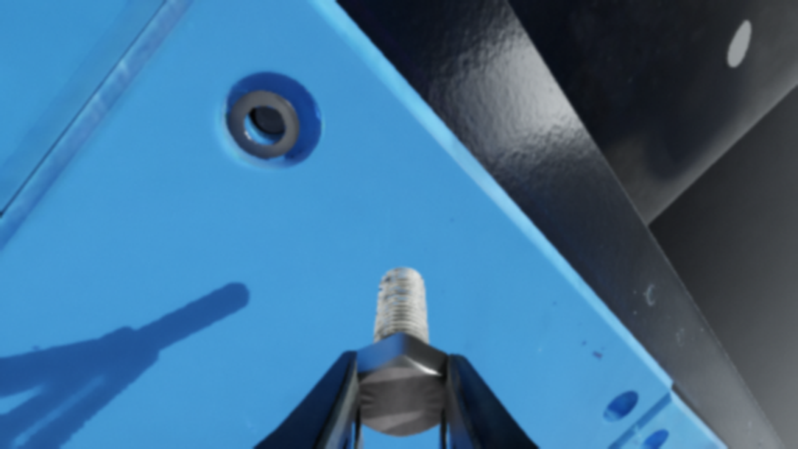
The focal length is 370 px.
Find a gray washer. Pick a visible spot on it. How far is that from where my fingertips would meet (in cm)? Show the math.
Where the fingertips would meet: at (399, 375), depth ≈ 9.3 cm
Gray washer: at (239, 109), depth ≈ 16.2 cm
Forward = object depth − fingertip depth = 16.2 − 9.3 = 6.9 cm
Right of the fingertips ≈ -6.9 cm
Down from the fingertips ≈ -8.7 cm
Total distance = √(forward² + right² + down²) = √(6.9² + (-6.9)² + (-8.7)²) = 13.1 cm
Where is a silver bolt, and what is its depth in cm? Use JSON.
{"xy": [388, 398], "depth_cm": 8.7}
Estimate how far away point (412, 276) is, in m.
0.125
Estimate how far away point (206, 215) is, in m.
0.165
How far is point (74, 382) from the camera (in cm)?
17.7
